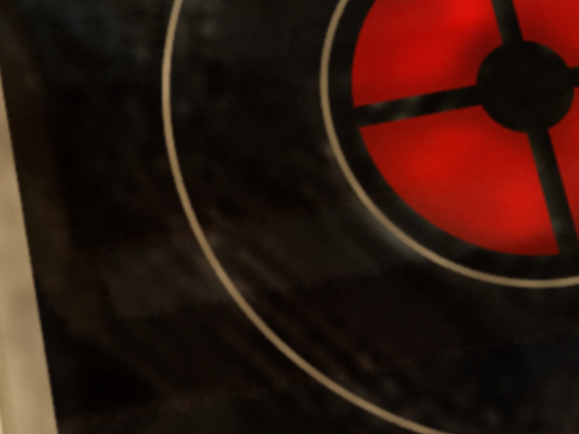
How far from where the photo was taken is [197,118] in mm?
181

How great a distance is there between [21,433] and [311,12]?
7.5 cm

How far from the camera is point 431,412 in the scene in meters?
0.171

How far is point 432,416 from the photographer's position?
0.559ft

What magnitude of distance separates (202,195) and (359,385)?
0.116ft

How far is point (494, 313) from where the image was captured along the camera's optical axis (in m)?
0.175

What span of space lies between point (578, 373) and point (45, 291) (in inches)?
2.99

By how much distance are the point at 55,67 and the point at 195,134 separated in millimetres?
23

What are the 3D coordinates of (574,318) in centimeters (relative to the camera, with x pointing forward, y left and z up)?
(17.5, -4.0, -1.4)

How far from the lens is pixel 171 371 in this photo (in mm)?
170

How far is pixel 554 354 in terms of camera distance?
0.570ft

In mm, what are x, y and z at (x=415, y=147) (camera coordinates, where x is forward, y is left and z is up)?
(181, -18, 10)

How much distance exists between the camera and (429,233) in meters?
0.178

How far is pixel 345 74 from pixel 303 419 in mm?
52

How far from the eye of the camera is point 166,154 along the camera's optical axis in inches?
7.05

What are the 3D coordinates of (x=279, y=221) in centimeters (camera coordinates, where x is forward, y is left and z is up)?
(17.7, 0.1, -0.1)

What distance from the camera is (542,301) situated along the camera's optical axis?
0.176 meters
